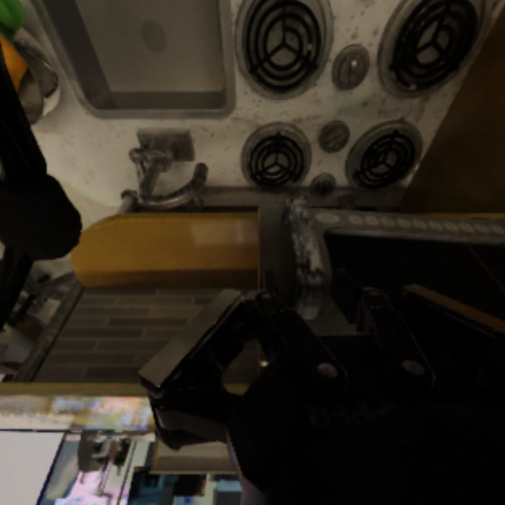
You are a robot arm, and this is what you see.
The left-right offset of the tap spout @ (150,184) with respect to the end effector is 7.2 inches to the left.
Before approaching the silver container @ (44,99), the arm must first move 13.0 inches to the left and 6.6 inches up.
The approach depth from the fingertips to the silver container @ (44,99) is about 10.0 inches.
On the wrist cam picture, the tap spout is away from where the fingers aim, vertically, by 2.2 inches up.
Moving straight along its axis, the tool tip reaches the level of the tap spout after 8.4 inches.
